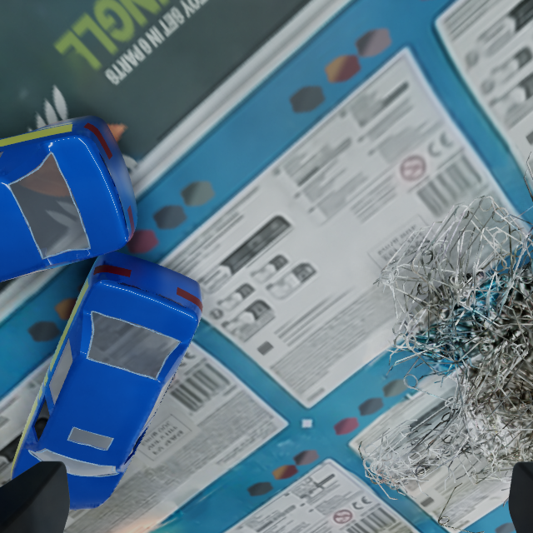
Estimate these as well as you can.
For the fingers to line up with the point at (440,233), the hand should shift 7.2 centimetres to the right.
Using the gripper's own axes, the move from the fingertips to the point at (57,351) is 8.8 centimetres to the left, 3.1 centimetres down and 12.3 centimetres forward.
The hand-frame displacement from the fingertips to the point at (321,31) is 1.5 centimetres to the right, 8.9 centimetres up and 13.1 centimetres forward.
